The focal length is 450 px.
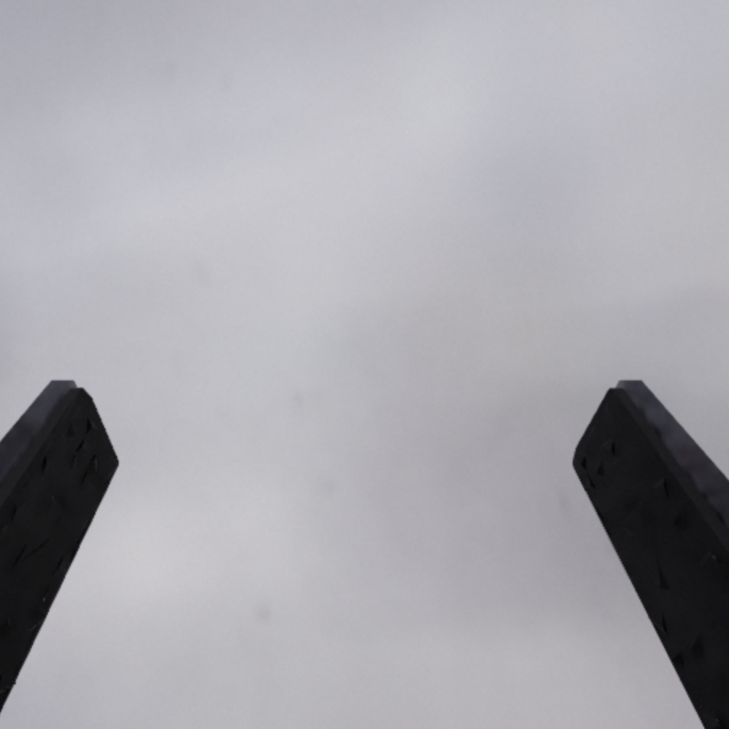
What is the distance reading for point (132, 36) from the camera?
0.673 feet

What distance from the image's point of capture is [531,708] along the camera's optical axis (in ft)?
0.589

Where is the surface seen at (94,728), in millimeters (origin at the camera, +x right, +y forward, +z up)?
(-110, 178, -147)

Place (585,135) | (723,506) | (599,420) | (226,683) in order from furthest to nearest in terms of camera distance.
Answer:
1. (585,135)
2. (226,683)
3. (599,420)
4. (723,506)

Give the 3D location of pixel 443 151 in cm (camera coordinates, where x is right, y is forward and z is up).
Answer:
(3.4, 20.0, 9.5)

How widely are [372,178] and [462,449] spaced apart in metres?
0.124

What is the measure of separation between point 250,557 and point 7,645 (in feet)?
0.426

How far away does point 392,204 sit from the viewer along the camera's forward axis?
7.78 inches

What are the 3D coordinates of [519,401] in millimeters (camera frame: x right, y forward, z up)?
(64, 190, -15)

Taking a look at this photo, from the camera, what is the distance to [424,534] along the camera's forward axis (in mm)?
185

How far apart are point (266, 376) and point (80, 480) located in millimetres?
114

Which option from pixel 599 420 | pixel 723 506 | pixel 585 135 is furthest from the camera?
pixel 585 135

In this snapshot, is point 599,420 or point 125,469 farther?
point 125,469

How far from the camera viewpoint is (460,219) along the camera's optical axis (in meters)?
0.197

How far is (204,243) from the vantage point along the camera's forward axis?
0.643 ft

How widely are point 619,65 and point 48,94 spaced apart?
10.40 inches

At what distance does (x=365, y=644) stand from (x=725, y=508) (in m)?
0.157

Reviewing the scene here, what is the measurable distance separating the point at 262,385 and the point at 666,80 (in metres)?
0.222

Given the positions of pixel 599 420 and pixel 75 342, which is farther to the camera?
pixel 75 342

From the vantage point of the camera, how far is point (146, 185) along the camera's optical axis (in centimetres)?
19.8

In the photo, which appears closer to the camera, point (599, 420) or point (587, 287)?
point (599, 420)

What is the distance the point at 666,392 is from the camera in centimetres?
19.0

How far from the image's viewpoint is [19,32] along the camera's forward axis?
8.09 inches
